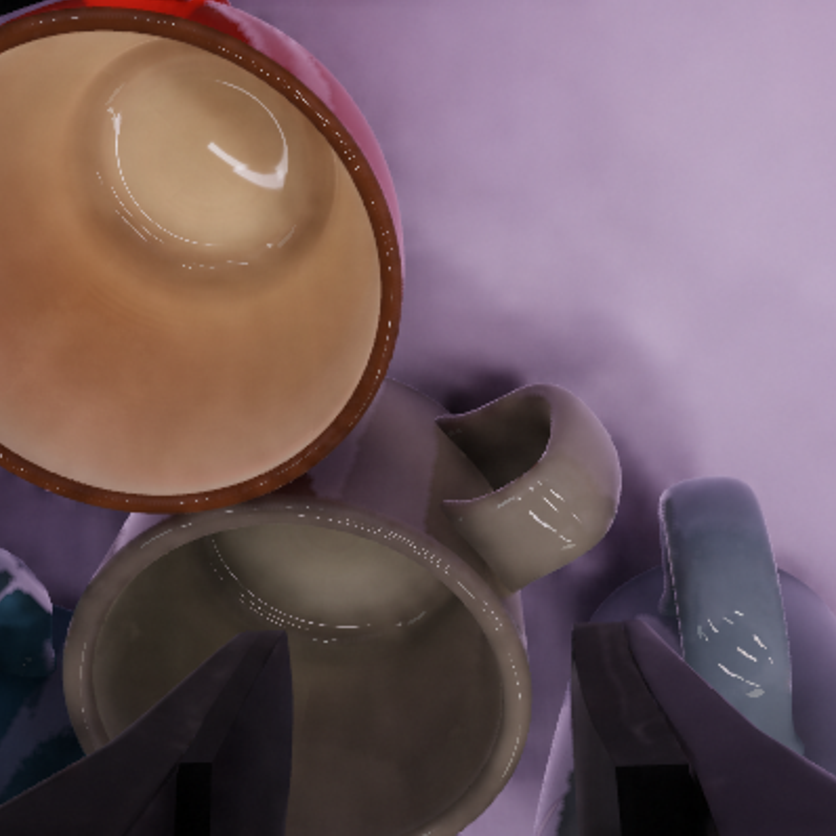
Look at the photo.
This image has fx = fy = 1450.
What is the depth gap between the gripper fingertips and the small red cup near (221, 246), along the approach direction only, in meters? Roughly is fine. Approx. 0.09 meters.
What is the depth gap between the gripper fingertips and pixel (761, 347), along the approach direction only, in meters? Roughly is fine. Approx. 0.08 meters.
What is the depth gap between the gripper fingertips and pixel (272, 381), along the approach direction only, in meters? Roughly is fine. Approx. 0.06 meters.
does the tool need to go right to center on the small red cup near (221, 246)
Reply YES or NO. NO.
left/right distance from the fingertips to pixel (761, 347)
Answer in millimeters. Right: 54 millimeters.
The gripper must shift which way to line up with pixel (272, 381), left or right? Left.
